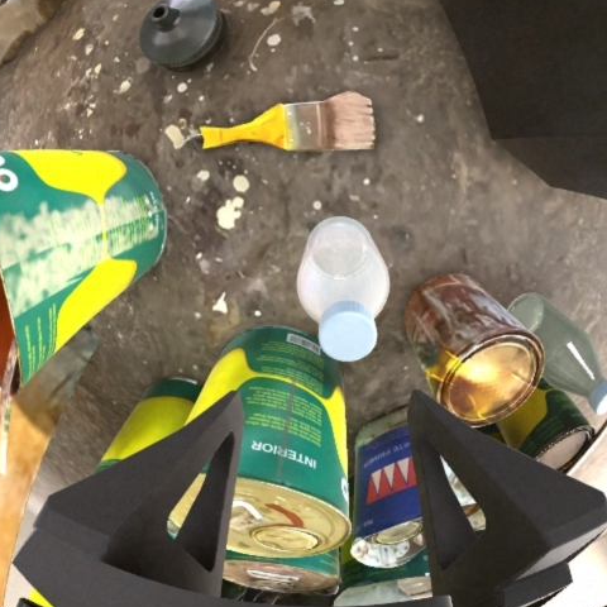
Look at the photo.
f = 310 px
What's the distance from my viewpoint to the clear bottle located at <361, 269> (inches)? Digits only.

7.6

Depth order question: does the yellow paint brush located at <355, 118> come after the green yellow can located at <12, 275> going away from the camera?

yep

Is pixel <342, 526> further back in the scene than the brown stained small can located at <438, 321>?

nope

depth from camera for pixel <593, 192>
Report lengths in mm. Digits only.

171

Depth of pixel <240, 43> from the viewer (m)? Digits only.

0.235

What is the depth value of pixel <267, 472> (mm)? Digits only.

189

